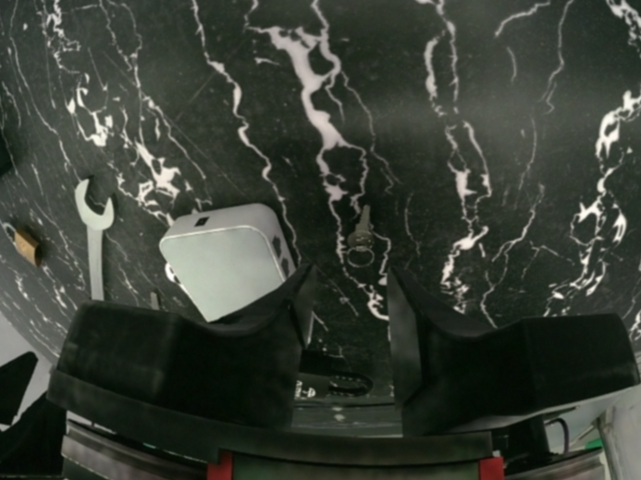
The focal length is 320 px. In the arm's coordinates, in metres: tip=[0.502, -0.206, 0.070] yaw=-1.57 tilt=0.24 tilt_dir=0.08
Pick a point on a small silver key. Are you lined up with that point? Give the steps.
Small silver key: pixel (360, 236)
Going straight down, the gripper lands at: (354, 219)
Offset right in the image ≈ 0.003 m
Offset up in the image ≈ -0.009 m
Image right, in the arm's axes = (cos(yaw), sin(yaw)) = (cos(-1.57), sin(-1.57)) = (0.001, -1.000)
Image up, in the arm's axes = (-sin(yaw), cos(yaw)) = (1.000, 0.001)
Move = offset right × image right + offset up × image up = 0.003 × (0.001, -1.000) + (-0.009) × (1.000, 0.001) = (-0.009, -0.003) m
New position = tip + move = (0.502, -0.206) + (-0.009, -0.003) = (0.493, -0.209) m
Length of the move = √((-0.009)² + (-0.003)²) = 0.009 m
Lined up (within 0.02 m)? 0.009 < 0.02, so yes
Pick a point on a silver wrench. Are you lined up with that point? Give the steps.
Silver wrench: pixel (99, 219)
Going straight down, the gripper lands at: (354, 219)
Offset right in the image ≈ -0.173 m
Offset up in the image ≈ 0.002 m
Image right, in the arm's axes = (cos(yaw), sin(yaw)) = (cos(-1.57), sin(-1.57)) = (0.001, -1.000)
Image up, in the arm's axes = (-sin(yaw), cos(yaw)) = (1.000, 0.001)
Move = offset right × image right + offset up × image up = -0.173 × (0.001, -1.000) + 0.002 × (1.000, 0.001) = (0.002, 0.173) m
New position = tip + move = (0.502, -0.206) + (0.002, 0.173) = (0.504, -0.033) m
Length of the move = √(0.002² + 0.173²) = 0.173 m
Lined up (within 0.02 m)? 0.173 ≥ 0.02, so no
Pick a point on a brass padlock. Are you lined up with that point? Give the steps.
Brass padlock: pixel (29, 247)
Going straight down, the gripper lands at: (354, 219)
Offset right in the image ≈ -0.299 m
Offset up in the image ≈ -0.025 m
Image right, in the arm's axes = (cos(yaw), sin(yaw)) = (cos(-1.57), sin(-1.57)) = (0.001, -1.000)
Image up, in the arm's axes = (-sin(yaw), cos(yaw)) = (1.000, 0.001)
Move = offset right × image right + offset up × image up = -0.299 × (0.001, -1.000) + (-0.025) × (1.000, 0.001) = (-0.025, 0.299) m
New position = tip + move = (0.502, -0.206) + (-0.025, 0.299) = (0.477, 0.093) m
Length of the move = √((-0.025)² + 0.299²) = 0.300 m
Lined up (within 0.02 m)? 0.300 ≥ 0.02, so no
